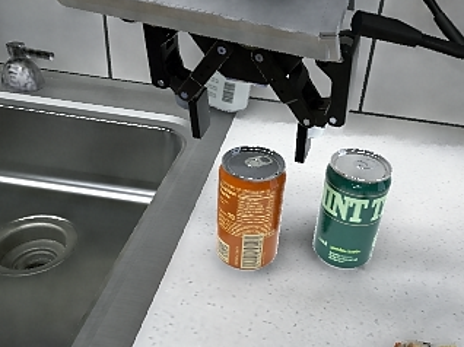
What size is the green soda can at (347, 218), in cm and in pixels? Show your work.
Actual size ≈ 11.2 cm
Opposite edges: (335, 268), (365, 150)
Size in pixels = √((365 − 335)² + (268 − 150)²) = 122 px
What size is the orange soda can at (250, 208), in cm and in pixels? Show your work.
Actual size ≈ 11.2 cm
Opposite edges: (248, 271), (253, 146)
Size in pixels = √((253 − 248)² + (271 − 146)²) = 125 px
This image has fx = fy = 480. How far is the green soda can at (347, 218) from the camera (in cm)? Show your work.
Distance from the camera = focal length × actual size ÷ size in pixels = 480 × 11.2 ÷ 122 = 44.1 cm
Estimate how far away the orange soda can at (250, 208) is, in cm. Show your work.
Distance from the camera = focal length × actual size ÷ size in pixels = 480 × 11.2 ÷ 125 = 43.0 cm
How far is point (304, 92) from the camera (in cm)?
34.0
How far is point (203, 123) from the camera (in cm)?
37.6
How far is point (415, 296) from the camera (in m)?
0.432
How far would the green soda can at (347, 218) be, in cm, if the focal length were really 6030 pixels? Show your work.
Distance from the camera = focal length × actual size ÷ size in pixels = 6030 × 11.2 ÷ 122 = 553.6 cm
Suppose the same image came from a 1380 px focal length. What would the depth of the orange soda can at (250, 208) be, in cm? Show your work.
Distance from the camera = focal length × actual size ÷ size in pixels = 1380 × 11.2 ÷ 125 = 123.6 cm
